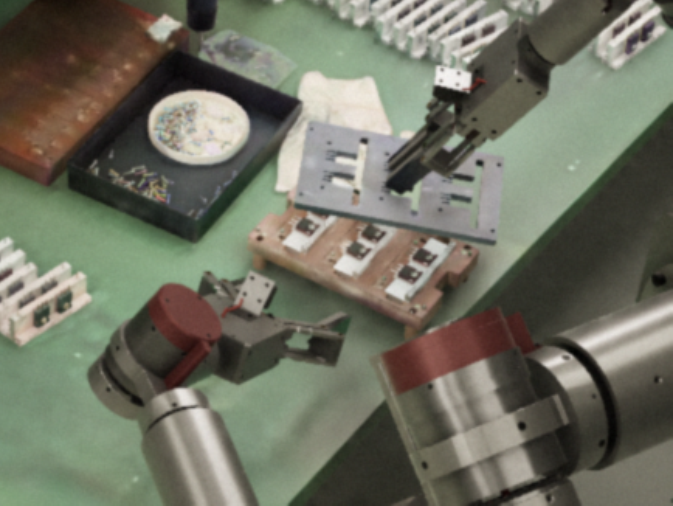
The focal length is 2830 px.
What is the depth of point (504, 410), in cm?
197.7
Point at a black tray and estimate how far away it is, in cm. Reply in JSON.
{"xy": [131, 124], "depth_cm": 296.1}
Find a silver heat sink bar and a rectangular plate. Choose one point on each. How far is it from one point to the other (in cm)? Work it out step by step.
Silver heat sink bar: at (371, 239), depth ≈ 279.8 cm
Rectangular plate: at (314, 182), depth ≈ 275.4 cm
Gap across the image ≈ 8.0 cm
Depth gap = 279.8 - 275.4 = 4.4 cm
Total distance = sqrt(gap across the image^2 + depth gap^2) = sqrt(8.0^2 + 4.4^2) = 9.1 cm
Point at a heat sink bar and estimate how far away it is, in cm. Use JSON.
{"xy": [434, 39], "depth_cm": 305.8}
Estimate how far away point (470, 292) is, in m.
2.811
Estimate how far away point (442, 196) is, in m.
2.766
